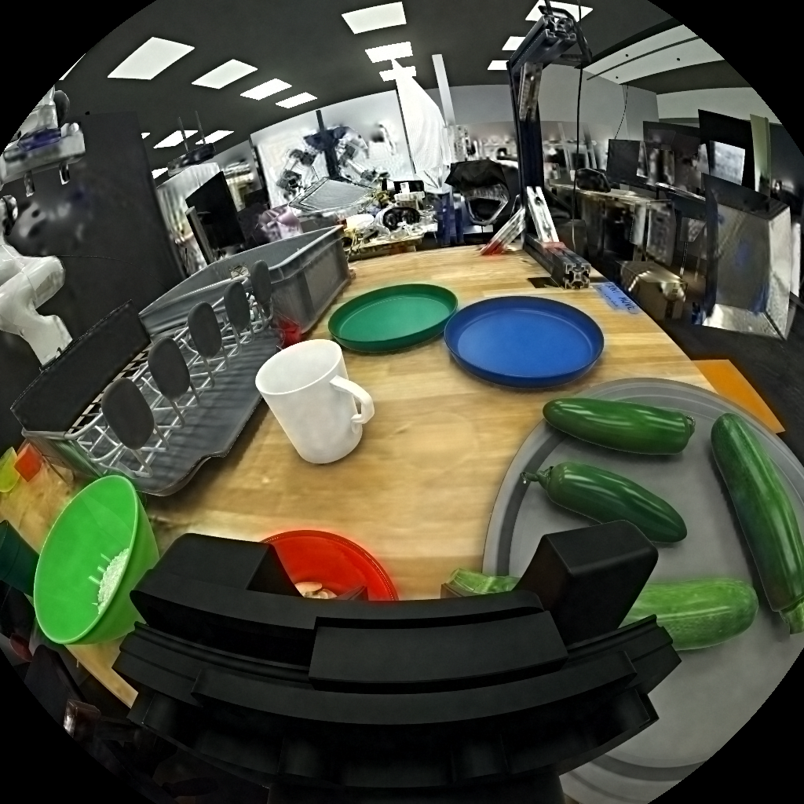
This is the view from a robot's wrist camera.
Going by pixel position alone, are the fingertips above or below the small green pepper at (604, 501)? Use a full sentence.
In the camera image, the fingertips are below the small green pepper at (604, 501).

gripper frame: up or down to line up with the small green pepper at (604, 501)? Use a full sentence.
In the gripper frame, the vertical direction toward the small green pepper at (604, 501) is up.

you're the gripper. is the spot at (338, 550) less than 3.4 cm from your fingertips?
No

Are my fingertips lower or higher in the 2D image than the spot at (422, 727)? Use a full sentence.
The fingertips are higher in the 2D image.

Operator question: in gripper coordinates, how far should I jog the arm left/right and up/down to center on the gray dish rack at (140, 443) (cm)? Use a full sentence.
In the tool frame, pointing the fingers straight at the gray dish rack at (140, 443) calls for a shift of 20.6 cm to the left and 4.0 cm up.

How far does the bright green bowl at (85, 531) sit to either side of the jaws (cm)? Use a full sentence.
The lateral shift required before the jaws line up with the bright green bowl at (85, 531) is 30.6 cm to the left.

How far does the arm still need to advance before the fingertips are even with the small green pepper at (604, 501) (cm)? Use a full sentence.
Moving straight along its axis, the tool tip reaches the level of the small green pepper at (604, 501) after 3.2 cm.

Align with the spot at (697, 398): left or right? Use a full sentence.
From the hand's current position, the spot at (697, 398) is to the right.

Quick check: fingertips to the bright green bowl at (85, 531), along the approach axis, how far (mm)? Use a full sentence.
Only counting the approach direction, the bright green bowl at (85, 531) is forward of the fingertip plane by 43 mm.

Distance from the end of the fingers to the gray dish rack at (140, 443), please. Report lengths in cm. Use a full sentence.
The distance from the fingertips to the gray dish rack at (140, 443) is 22.4 cm.

